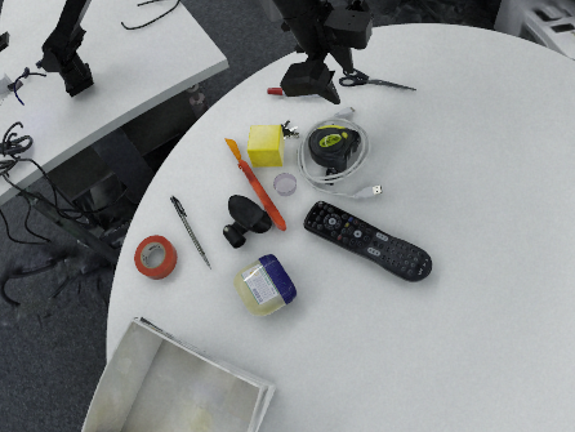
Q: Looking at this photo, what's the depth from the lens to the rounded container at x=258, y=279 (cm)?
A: 48.1
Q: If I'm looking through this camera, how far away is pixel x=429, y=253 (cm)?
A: 51.2
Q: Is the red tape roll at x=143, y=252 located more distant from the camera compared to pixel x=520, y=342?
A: yes
